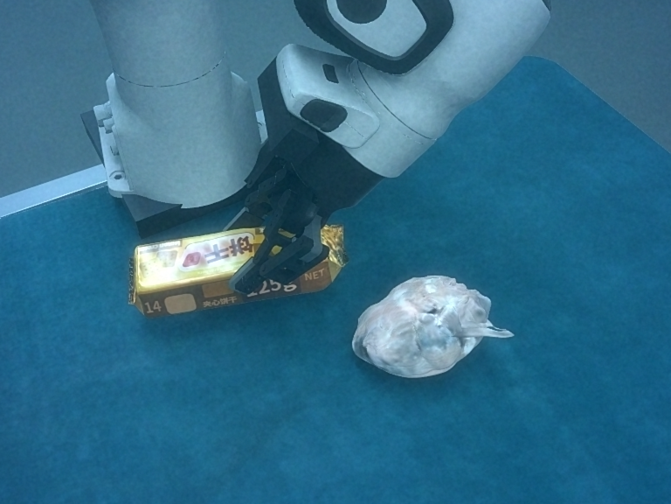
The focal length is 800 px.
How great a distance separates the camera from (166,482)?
0.640 meters

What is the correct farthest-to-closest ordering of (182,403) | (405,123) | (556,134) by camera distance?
(556,134) > (182,403) > (405,123)

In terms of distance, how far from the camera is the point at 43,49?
237.0 centimetres

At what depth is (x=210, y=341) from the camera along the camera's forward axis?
0.733 m

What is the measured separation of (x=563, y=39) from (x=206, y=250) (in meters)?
1.874

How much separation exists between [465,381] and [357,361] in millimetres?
96

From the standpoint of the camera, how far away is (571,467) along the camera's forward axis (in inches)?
25.00

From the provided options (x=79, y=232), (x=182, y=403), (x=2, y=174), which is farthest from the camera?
(x=2, y=174)

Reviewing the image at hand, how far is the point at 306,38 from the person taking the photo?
2352 millimetres

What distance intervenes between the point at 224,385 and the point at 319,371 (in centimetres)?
8.5

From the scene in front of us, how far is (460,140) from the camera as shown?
2.984ft

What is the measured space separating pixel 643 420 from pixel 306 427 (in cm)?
28.1

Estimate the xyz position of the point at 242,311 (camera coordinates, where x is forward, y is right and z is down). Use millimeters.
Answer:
(755, -88, 56)

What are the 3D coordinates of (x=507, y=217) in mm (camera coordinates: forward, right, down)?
(824, 178, -36)

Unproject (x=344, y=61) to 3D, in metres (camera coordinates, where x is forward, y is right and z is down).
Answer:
(0.605, 0.007, -0.145)

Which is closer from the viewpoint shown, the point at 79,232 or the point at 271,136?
the point at 271,136

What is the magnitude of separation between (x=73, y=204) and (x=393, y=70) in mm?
461

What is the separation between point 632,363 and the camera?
2.292 ft

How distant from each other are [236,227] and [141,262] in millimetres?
89

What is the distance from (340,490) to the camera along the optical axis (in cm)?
63.0

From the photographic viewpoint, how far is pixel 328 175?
0.610m

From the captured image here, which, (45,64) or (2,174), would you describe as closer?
(2,174)

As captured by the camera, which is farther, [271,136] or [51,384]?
[51,384]
